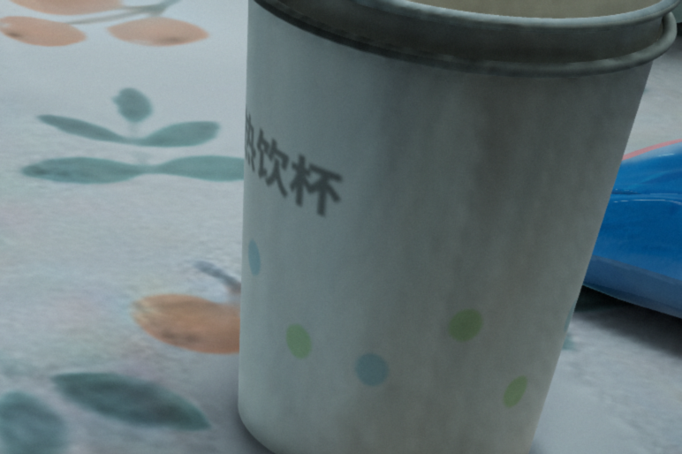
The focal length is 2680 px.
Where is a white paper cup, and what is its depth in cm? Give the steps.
Position in the image: (426, 307)
Edge pixels: (242, 243), (591, 253)
Span in the image = √((591 − 242)² + (253 − 243)²) = 349 px
True span ≈ 5.7 cm
Distance from the camera = focal length × true span / span in the image = 2680 × 5.7 / 349 = 43.8 cm
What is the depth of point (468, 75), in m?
0.41
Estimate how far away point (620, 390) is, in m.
0.49
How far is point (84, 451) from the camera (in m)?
0.44
